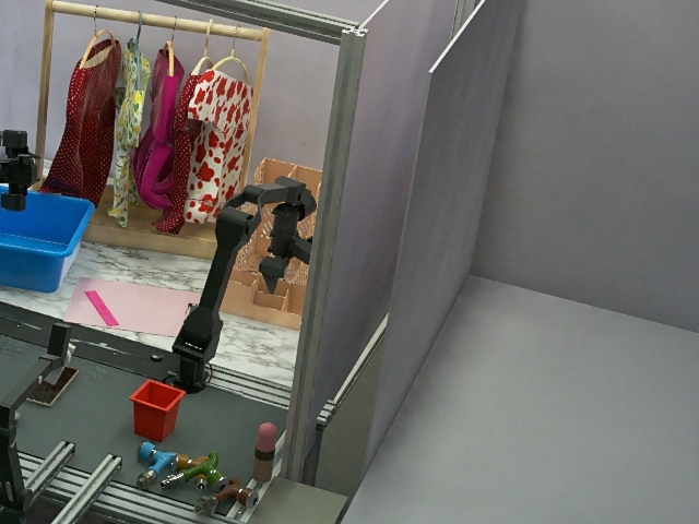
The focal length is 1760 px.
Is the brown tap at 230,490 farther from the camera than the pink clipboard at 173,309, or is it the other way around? The pink clipboard is farther.
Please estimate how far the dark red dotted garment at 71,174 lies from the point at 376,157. About 0.91 meters, straight-line.
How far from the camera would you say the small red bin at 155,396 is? The camera is 3.78 meters from the small red bin at 155,396.
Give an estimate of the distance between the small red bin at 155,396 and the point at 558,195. That's roughly 1.26 meters.
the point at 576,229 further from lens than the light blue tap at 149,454 yes
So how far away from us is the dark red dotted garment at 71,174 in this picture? Roughly 4.34 meters from the viewpoint.
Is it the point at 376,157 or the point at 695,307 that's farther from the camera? That's the point at 695,307.
